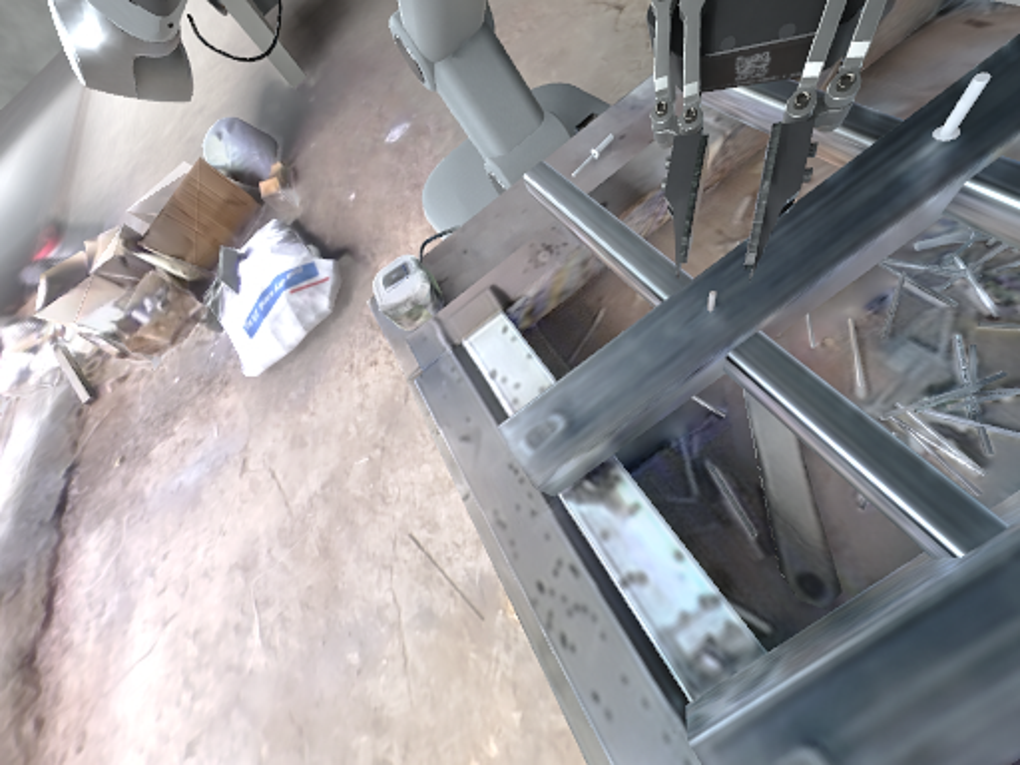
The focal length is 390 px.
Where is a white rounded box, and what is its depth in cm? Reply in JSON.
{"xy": [405, 289], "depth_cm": 34.3}
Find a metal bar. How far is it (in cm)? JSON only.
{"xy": [550, 263], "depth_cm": 28.9}
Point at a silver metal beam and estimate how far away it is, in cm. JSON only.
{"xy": [672, 612], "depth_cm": 18.2}
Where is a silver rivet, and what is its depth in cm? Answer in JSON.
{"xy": [979, 78], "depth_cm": 15.4}
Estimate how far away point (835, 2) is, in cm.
14.0
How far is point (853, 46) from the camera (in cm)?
13.9
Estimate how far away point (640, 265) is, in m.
0.218
